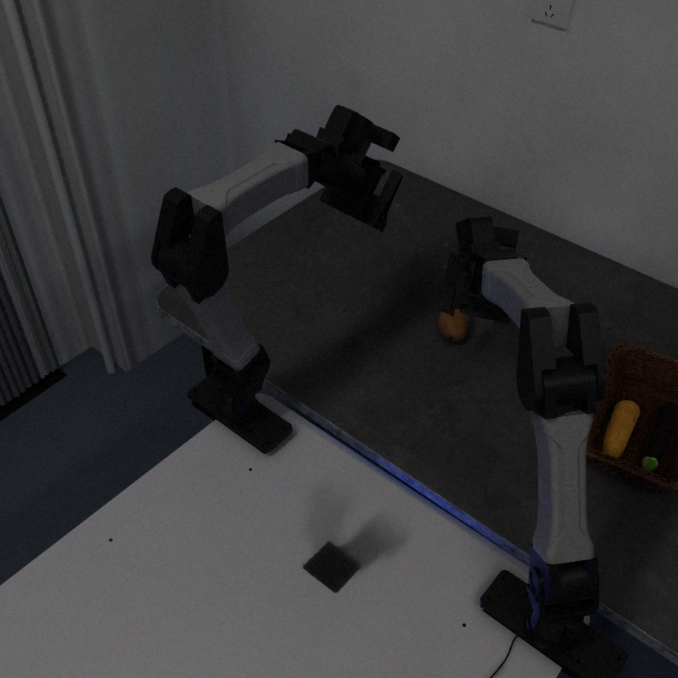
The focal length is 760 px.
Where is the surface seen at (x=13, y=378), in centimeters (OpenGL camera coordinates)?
(-97.8, -11.8, -230.1)

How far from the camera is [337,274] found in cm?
164.7

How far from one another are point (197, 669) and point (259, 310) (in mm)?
732

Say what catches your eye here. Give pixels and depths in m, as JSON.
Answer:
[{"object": "dark purple eggplant", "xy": [656, 450], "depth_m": 1.255}, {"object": "yellow corn cob", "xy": [617, 426], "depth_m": 1.283}]

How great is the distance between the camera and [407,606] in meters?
1.10

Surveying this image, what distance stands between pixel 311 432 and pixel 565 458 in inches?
20.13

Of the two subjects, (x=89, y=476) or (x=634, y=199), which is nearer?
(x=634, y=199)

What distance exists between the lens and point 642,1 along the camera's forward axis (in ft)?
4.48

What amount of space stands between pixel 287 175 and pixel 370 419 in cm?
47.8

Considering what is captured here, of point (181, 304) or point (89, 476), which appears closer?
point (181, 304)

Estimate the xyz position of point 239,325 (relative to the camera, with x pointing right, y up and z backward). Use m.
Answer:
(-0.153, 0.021, -1.180)

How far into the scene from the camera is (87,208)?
2030 mm

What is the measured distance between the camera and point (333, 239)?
1.74m

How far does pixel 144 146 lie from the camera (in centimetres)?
208.1

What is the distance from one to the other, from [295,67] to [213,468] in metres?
1.20

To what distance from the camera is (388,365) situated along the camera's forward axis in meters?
1.45

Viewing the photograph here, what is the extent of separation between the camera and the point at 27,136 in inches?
78.62

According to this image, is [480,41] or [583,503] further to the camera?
[480,41]
